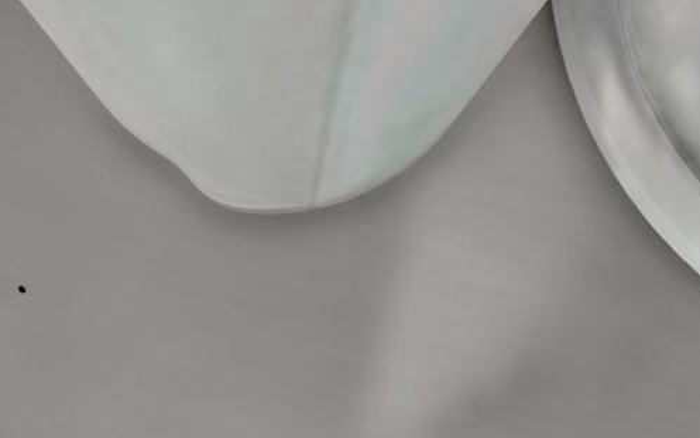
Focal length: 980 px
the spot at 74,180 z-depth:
10.7 inches
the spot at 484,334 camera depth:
10.8 inches
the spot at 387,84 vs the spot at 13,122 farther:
the spot at 13,122
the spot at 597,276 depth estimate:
11.0 inches
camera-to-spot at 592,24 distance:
10.6 inches
